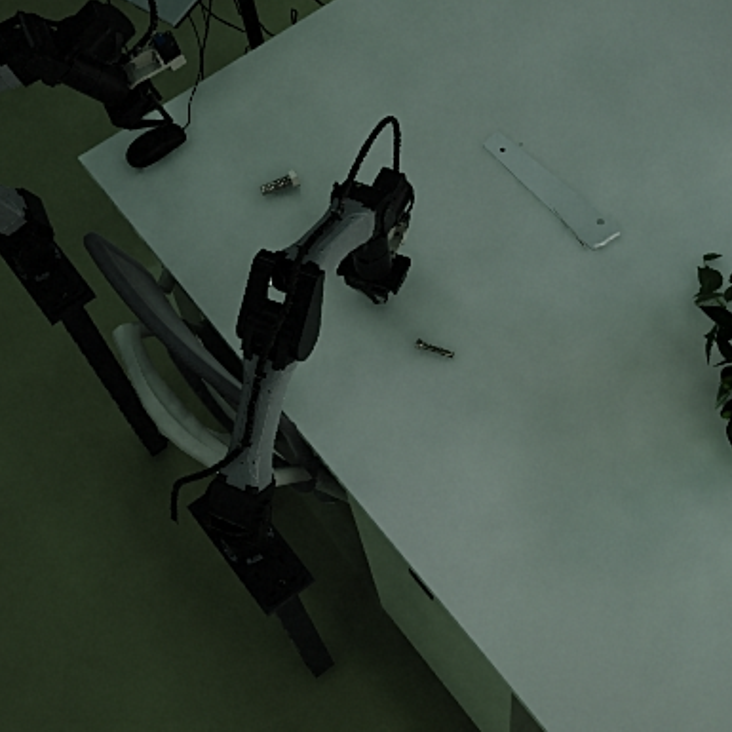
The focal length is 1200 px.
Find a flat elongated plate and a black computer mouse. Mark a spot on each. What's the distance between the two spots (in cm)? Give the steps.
Flat elongated plate: pixel (586, 231), depth ≈ 197.9 cm
Black computer mouse: pixel (141, 154), depth ≈ 207.1 cm
Offset across the image ≈ 77.2 cm
Depth offset = 207.1 - 197.9 = 9.2 cm
Distance = √(offset across the image² + depth offset²) = √(77.2² + 9.2²) = 77.7 cm
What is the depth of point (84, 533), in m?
2.562
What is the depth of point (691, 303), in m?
1.908
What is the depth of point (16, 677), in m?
2.424
